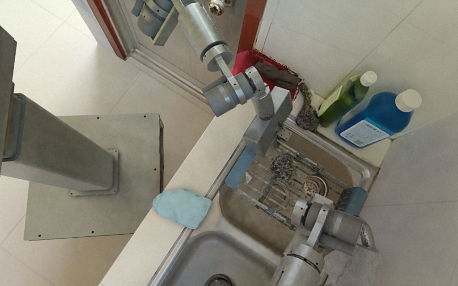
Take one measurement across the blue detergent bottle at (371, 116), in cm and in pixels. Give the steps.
True size ≈ 11.4 cm
Endpoints: (361, 102), (387, 137)
Size in pixels = √((387 − 361)² + (137 − 102)²) = 44 px
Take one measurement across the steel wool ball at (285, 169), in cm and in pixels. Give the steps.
True size ≈ 6.8 cm
Endpoints: (279, 178), (293, 160)
Size in pixels = √((293 − 279)² + (178 − 160)²) = 23 px
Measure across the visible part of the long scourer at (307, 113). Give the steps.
True size ≈ 13.6 cm
Endpoints: (306, 130), (309, 88)
Size in pixels = √((309 − 306)² + (130 − 88)²) = 42 px
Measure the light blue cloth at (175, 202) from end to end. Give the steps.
True size ≈ 14.3 cm
Endpoints: (158, 194), (204, 216)
Size in pixels = √((204 − 158)² + (216 − 194)²) = 51 px
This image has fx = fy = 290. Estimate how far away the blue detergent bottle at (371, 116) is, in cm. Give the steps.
Depth = focal length × true size ÷ size in pixels = 290 × 11.4 ÷ 44 = 75.1 cm
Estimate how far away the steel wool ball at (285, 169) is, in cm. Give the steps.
Depth = focal length × true size ÷ size in pixels = 290 × 6.8 ÷ 23 = 85.7 cm
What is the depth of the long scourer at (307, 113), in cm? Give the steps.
Depth = focal length × true size ÷ size in pixels = 290 × 13.6 ÷ 42 = 93.9 cm
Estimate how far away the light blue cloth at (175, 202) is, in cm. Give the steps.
Depth = focal length × true size ÷ size in pixels = 290 × 14.3 ÷ 51 = 81.3 cm
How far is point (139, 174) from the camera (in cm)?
124.2
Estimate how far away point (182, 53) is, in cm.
149.2
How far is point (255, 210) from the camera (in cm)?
103.0
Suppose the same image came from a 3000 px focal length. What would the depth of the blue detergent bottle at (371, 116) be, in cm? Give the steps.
Depth = focal length × true size ÷ size in pixels = 3000 × 11.4 ÷ 44 = 777.3 cm
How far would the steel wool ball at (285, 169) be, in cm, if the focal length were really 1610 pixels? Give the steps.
Depth = focal length × true size ÷ size in pixels = 1610 × 6.8 ÷ 23 = 476.0 cm
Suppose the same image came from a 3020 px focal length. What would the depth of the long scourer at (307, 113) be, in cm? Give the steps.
Depth = focal length × true size ÷ size in pixels = 3020 × 13.6 ÷ 42 = 977.9 cm
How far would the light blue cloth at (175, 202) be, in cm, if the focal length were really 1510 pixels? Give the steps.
Depth = focal length × true size ÷ size in pixels = 1510 × 14.3 ÷ 51 = 423.4 cm
